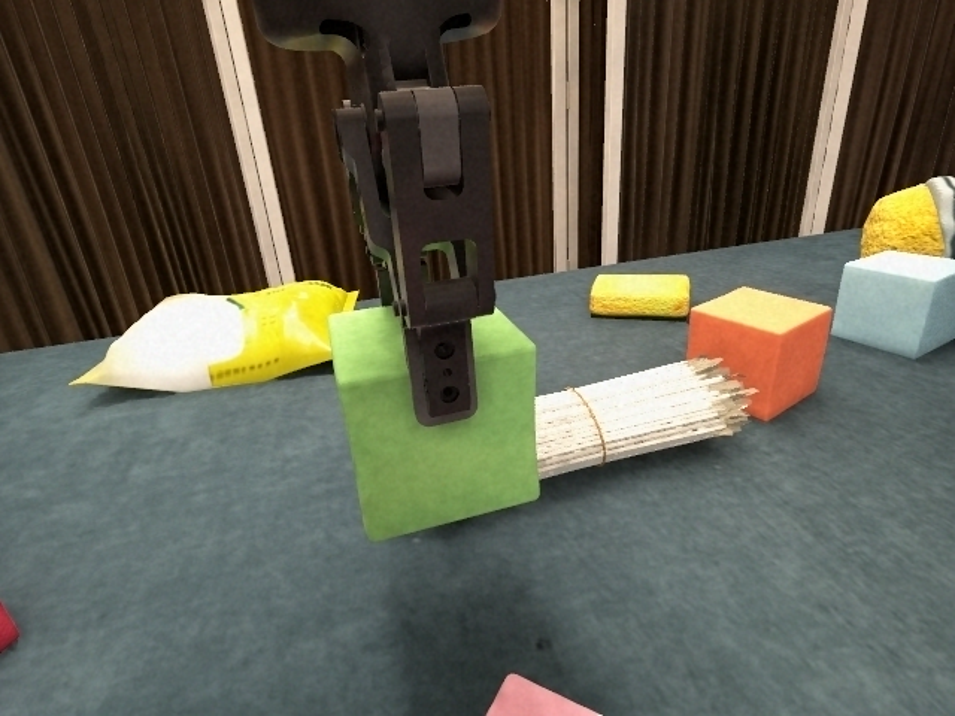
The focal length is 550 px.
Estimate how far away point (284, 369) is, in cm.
51.5
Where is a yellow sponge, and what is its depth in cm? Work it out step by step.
Location: (675, 290)
Opposite edges: (590, 298), (689, 298)
Size in the image = 689 - 590 = 99 px
True size ≈ 9.8 cm
Distance = focal length * true size / size in the image = 550 * 9.8 / 99 = 54.4 cm
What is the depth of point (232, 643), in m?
0.261
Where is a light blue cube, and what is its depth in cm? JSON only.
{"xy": [910, 311], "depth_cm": 45.1}
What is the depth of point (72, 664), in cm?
25.7
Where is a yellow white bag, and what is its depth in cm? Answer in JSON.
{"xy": [245, 334], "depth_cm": 51.4}
